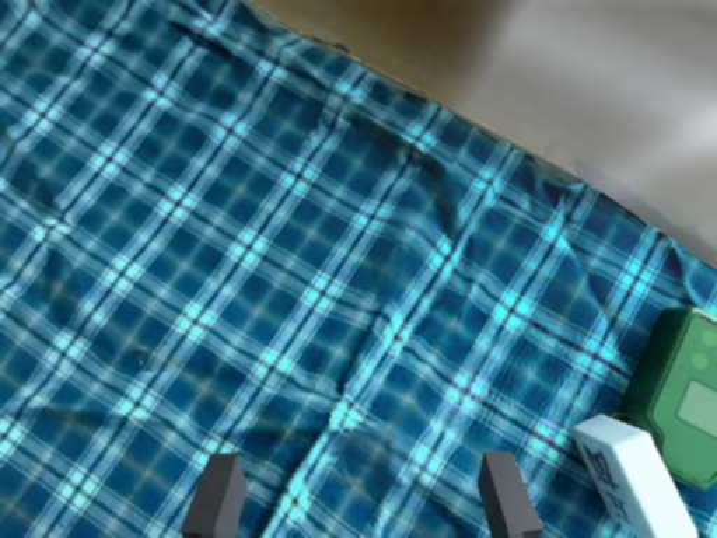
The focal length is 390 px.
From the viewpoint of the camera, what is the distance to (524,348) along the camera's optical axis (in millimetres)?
163

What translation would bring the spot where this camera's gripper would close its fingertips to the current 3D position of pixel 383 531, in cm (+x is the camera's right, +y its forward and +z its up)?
(0.9, 4.9, -4.8)

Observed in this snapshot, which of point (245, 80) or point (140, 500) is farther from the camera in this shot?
point (245, 80)

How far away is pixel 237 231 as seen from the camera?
171mm

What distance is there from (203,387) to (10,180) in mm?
128

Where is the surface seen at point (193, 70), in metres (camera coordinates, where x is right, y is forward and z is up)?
(-0.076, 0.180, 0.092)

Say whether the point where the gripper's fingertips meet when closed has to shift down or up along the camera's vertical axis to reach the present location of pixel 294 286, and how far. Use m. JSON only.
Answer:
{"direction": "up", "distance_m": 0.048}

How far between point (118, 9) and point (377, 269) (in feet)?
0.573

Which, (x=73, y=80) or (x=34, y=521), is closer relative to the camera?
(x=34, y=521)

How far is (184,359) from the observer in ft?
0.530

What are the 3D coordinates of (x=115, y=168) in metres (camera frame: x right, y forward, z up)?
(-0.109, 0.174, 0.045)

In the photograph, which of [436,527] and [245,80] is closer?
[436,527]

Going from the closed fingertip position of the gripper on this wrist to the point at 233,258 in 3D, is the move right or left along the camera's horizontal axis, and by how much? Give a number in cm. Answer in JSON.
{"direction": "left", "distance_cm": 5.5}

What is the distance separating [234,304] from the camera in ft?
0.542

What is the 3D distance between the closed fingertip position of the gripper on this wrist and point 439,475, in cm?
6.6

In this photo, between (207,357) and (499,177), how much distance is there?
5.82 inches

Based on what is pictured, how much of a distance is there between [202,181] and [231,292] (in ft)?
0.172

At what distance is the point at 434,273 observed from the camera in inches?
6.58

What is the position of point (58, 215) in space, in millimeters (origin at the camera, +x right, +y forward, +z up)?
(-132, 170, 24)

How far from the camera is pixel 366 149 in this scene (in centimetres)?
17.4

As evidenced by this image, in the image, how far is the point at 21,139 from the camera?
0.176 meters

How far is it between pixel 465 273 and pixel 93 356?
6.32 inches

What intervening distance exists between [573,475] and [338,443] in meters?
0.096

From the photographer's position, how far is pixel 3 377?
6.33 inches

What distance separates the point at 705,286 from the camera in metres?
0.168
